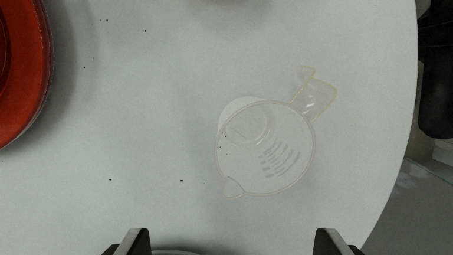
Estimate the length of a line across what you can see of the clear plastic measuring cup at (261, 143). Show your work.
Actual size ~ 10.0 cm
Endpoints: (217, 168), (326, 108)
Size in the image = sqrt((326 - 217)**2 + (168 - 108)**2) = 124 px
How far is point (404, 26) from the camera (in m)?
0.22
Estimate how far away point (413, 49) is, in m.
0.23
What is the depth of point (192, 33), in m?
0.21
